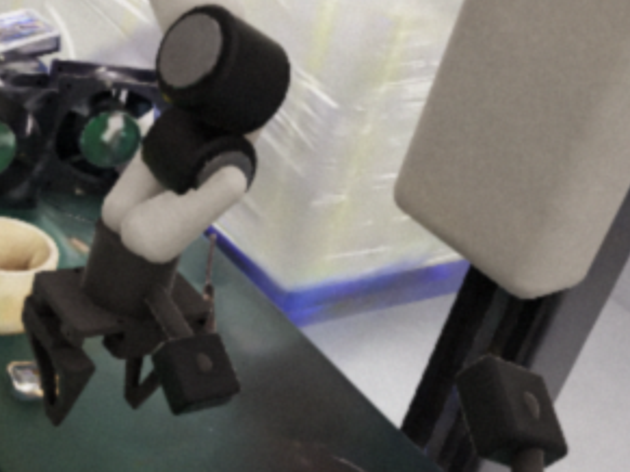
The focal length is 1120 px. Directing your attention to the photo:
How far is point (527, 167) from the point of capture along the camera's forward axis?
860 mm

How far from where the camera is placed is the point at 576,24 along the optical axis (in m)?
0.813

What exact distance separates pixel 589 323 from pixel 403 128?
3.504ft

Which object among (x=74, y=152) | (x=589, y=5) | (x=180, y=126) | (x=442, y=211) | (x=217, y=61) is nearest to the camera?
(x=217, y=61)

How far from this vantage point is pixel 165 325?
0.683 metres

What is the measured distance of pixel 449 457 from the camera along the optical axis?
1129 mm

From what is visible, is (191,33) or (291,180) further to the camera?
(291,180)

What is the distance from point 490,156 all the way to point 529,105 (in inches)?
2.15

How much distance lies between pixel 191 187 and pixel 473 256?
1.026 feet

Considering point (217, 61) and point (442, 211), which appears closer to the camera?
point (217, 61)

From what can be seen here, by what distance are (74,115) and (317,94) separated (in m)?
0.978

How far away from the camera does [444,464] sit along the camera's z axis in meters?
1.134

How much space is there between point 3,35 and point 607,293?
24.92 inches

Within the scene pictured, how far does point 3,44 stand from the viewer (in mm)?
1074

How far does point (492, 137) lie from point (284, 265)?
1321 millimetres

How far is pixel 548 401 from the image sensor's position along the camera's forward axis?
1.616 feet

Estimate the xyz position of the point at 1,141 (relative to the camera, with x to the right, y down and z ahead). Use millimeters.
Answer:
(-282, -85, 1011)

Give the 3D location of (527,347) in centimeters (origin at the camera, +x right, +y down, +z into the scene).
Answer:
(19.7, 10.3, 103.9)

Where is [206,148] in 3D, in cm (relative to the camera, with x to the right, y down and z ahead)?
(-6.4, -5.2, 66.8)

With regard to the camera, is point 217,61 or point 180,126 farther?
point 180,126

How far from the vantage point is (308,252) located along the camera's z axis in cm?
215.5

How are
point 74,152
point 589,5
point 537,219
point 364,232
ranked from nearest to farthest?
point 589,5
point 537,219
point 74,152
point 364,232

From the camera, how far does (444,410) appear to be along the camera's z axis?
43.50 inches
